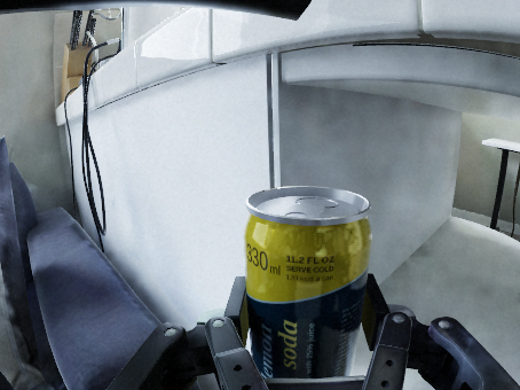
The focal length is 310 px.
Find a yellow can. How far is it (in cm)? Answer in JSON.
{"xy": [327, 277], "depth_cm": 11.5}
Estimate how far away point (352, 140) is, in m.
0.26
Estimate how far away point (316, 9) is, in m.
0.13
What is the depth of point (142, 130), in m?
0.35
